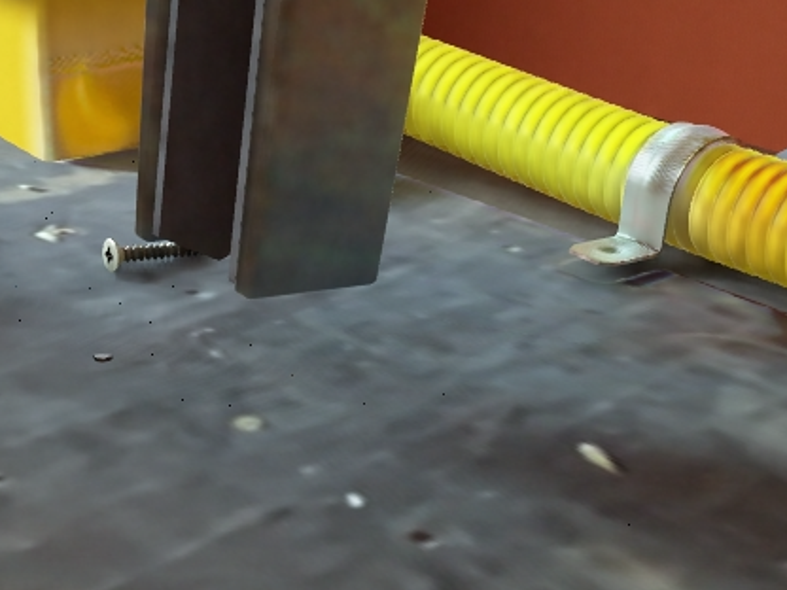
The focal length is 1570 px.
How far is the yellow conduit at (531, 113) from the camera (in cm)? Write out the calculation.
Actual size ~ 2.3 cm
Edges: (509, 177), (544, 79)
Apparent size = sqrt((544 - 509)**2 + (177 - 79)**2) = 104 px
Depth = focal length * actual size / apparent size = 1570 * 2.3 / 104 = 34.7 cm
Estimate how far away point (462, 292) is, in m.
0.319
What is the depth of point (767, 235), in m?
0.310
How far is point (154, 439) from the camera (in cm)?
26.0
